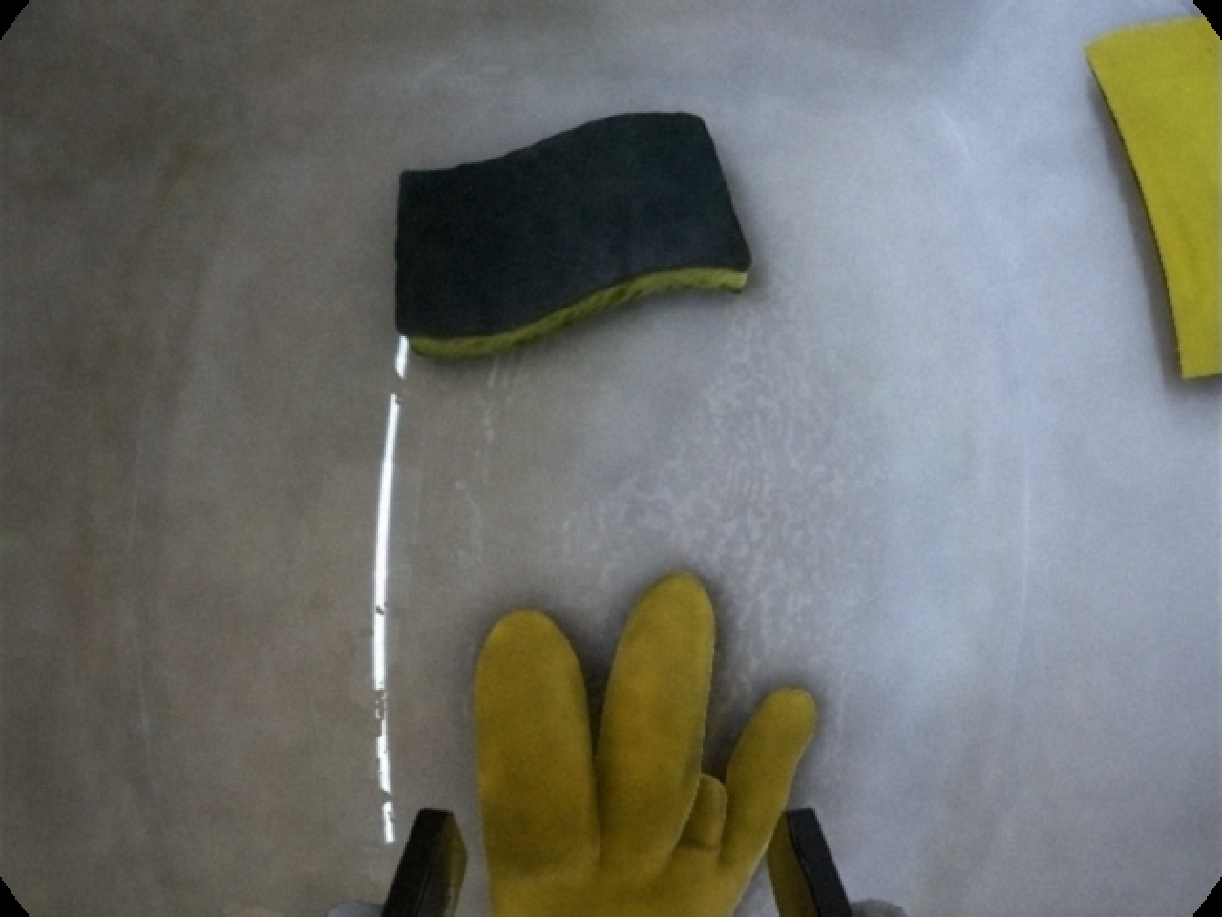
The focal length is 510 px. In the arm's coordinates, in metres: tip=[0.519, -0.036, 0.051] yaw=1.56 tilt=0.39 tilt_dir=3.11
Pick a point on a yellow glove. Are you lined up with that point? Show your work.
Yellow glove: pixel (610, 826)
Where the gripper would land: (613, 761)
Error right in the image ≈ -0.001 m
Error up in the image ≈ -0.021 m
Image right, in the arm's axes = (cos(yaw), sin(yaw)) = (cos(1.56), sin(1.56)) = (0.011, 1.000)
Image up, in the arm's axes = (-sin(yaw), cos(yaw)) = (-1.000, 0.011)
Move = error right × image right + error up × image up = -0.001 × (0.011, 1.000) + (-0.021) × (-1.000, 0.011) = (0.021, -0.001) m
New position = tip + move = (0.519, -0.036) + (0.021, -0.001) = (0.540, -0.037) m
Distance to move = √(0.021² + (-0.001)²) = 0.021 m
Lined up (within 0.02 m)? 0.021 ≥ 0.02, so no
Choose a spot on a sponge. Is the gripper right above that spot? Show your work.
Sponge: pixel (600, 205)
Where the gripper would land: (613, 761)
Error right in the image ≈ -0.004 m
Error up in the image ≈ 0.169 m
Image right, in the arm's axes = (cos(yaw), sin(yaw)) = (cos(1.56), sin(1.56)) = (0.011, 1.000)
Image up, in the arm's axes = (-sin(yaw), cos(yaw)) = (-1.000, 0.011)
Move = error right × image right + error up × image up = -0.004 × (0.011, 1.000) + 0.169 × (-1.000, 0.011) = (-0.169, -0.002) m
New position = tip + move = (0.519, -0.036) + (-0.169, -0.002) = (0.350, -0.038) m
Distance to move = √((-0.169)² + (-0.002)²) = 0.169 m
Lined up (within 0.02 m)? 0.169 ≥ 0.02, so no
